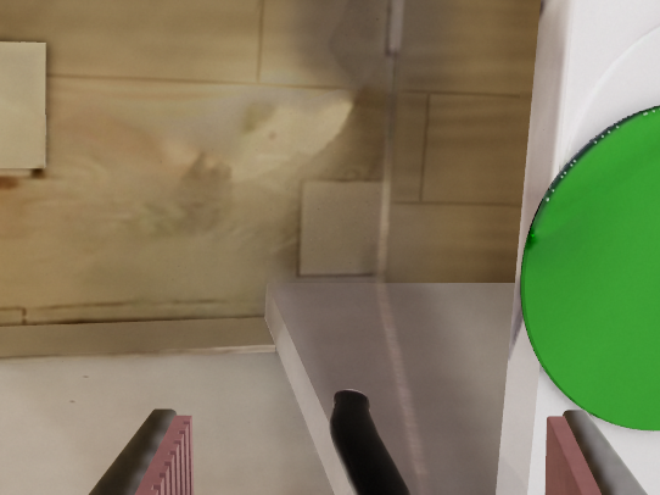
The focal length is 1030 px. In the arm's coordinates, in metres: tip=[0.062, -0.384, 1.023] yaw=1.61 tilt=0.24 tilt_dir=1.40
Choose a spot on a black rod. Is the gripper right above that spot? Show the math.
Black rod: pixel (363, 467)
Spot straight below the gripper: (160, 36)
Gap right in the picture ~ 0.088 m
Gap up in the picture ~ -0.207 m
Picture right, in the arm's axes = (cos(yaw), sin(yaw)) = (cos(1.61), sin(1.61)) = (-0.039, 0.999)
Picture up, in the arm's axes = (-sin(yaw), cos(yaw)) = (-0.999, -0.039)
Move = gap right * picture right + gap up * picture up = 0.088 * (-0.039, 0.999) + (-0.207) * (-0.999, -0.039) = (0.203, 0.096) m
Target = tip + move = (0.062, -0.384) + (0.203, 0.096) = (0.265, -0.288) m
Distance to move = sqrt(0.203**2 + 0.096**2) = 0.225 m
Lined up (within 0.02 m)? 0.225 >= 0.02, so no
